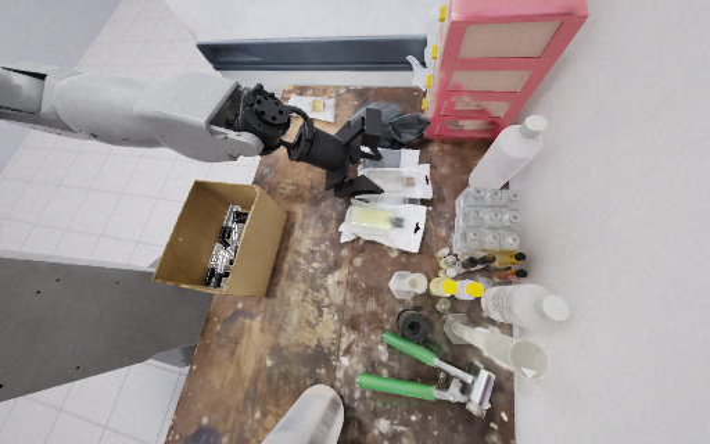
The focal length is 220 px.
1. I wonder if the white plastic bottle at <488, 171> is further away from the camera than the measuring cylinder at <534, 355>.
yes
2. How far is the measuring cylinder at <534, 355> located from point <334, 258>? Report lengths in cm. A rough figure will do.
It's about 32 centimeters.
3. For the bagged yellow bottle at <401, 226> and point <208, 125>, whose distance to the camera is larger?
The bagged yellow bottle at <401, 226> is more distant.
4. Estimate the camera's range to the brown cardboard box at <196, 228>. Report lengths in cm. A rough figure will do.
41 centimeters.
